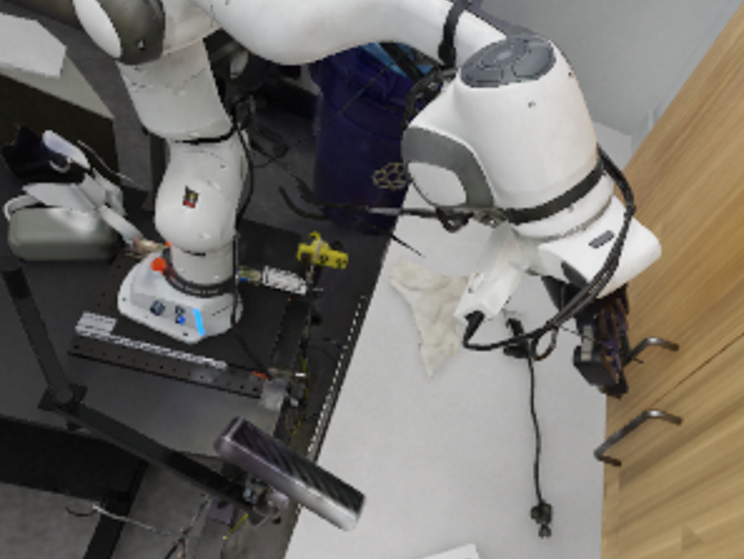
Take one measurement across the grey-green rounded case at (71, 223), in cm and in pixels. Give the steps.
Physical size ~ 15.5 cm
Opposite edges: (62, 183), (80, 260)
Size in the image = sqrt((80 - 62)**2 + (260 - 183)**2) = 79 px
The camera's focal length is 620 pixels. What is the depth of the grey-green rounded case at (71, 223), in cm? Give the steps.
Depth = focal length * physical size / size in the image = 620 * 15.5 / 79 = 121.6 cm
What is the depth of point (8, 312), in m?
1.143
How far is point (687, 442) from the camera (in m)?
0.539
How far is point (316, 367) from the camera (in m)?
2.202
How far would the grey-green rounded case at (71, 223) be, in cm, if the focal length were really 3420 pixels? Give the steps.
Depth = focal length * physical size / size in the image = 3420 * 15.5 / 79 = 671.0 cm
